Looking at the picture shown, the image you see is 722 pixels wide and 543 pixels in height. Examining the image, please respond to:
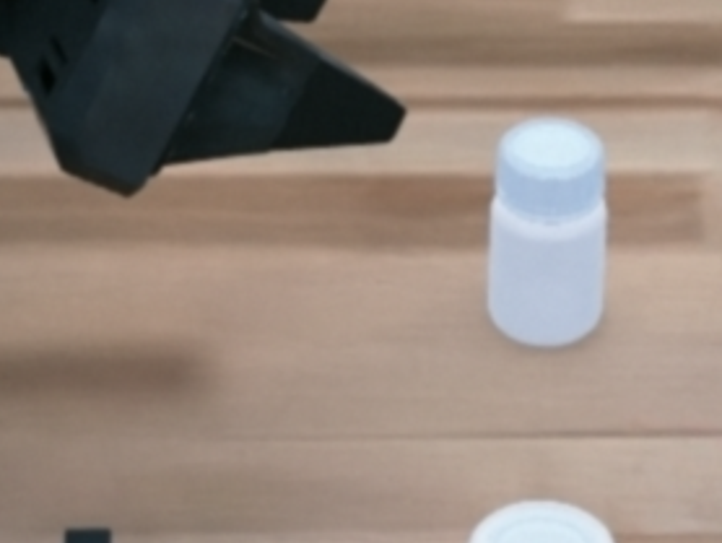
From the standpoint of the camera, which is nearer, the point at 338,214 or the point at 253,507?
the point at 253,507

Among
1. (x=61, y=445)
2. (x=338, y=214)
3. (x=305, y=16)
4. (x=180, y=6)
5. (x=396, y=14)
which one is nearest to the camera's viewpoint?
(x=180, y=6)

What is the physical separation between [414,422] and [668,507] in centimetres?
8.1

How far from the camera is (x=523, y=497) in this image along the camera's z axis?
1299 mm

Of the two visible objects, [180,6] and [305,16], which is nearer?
[180,6]

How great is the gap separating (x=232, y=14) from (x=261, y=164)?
1.162 feet

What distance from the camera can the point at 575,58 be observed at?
1.480 meters

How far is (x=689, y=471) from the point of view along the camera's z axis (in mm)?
1309

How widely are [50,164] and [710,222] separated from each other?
20.6 cm

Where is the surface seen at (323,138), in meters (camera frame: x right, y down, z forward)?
(-0.009, -0.033, 1.146)

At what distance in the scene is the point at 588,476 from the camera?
4.287 feet

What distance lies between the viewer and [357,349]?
1.354 metres

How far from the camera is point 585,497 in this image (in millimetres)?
1299

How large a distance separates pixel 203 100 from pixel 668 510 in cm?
23.7

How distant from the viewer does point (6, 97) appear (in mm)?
1460

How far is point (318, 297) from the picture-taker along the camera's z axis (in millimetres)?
1375

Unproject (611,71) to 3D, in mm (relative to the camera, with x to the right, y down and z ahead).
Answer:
(81, -64, 1474)
